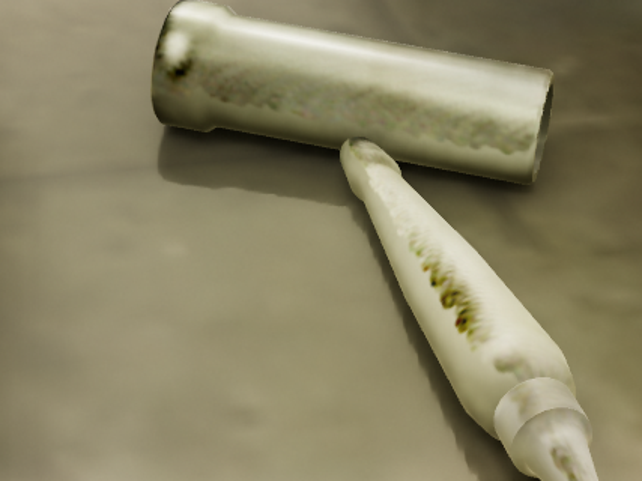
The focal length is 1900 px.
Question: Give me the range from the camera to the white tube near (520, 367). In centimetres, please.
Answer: Approximately 29.2 cm.

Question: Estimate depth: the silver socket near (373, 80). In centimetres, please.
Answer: Around 36.7 cm.

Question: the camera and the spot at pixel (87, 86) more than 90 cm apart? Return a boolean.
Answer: False

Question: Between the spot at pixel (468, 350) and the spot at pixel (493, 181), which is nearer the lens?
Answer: the spot at pixel (468, 350)

